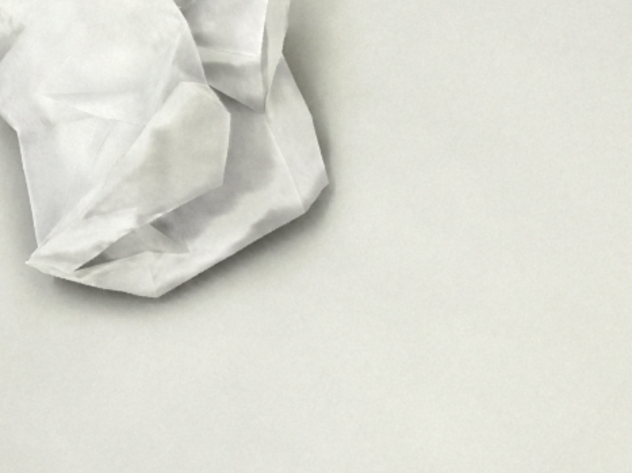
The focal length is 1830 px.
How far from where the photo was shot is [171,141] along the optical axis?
1.172ft

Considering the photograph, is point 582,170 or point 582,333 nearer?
point 582,333

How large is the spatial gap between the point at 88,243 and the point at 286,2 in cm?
8.0

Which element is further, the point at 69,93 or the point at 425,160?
the point at 425,160

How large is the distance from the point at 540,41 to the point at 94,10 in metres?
0.119

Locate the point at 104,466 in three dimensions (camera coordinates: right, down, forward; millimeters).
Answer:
(-42, 46, 368)

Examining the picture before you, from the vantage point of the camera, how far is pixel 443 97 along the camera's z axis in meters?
0.431

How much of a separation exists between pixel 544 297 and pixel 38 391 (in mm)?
112

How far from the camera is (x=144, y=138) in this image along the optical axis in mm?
356

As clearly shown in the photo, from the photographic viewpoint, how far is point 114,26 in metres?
0.379

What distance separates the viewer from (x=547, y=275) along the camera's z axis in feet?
1.330

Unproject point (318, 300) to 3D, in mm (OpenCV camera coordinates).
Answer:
(1, 14, 396)

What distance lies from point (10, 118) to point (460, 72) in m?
0.109

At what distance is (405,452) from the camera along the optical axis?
37.7 centimetres

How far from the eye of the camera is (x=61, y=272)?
378 millimetres

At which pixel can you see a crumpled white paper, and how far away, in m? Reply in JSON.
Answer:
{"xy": [156, 88], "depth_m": 0.371}

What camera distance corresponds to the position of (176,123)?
1.169 ft
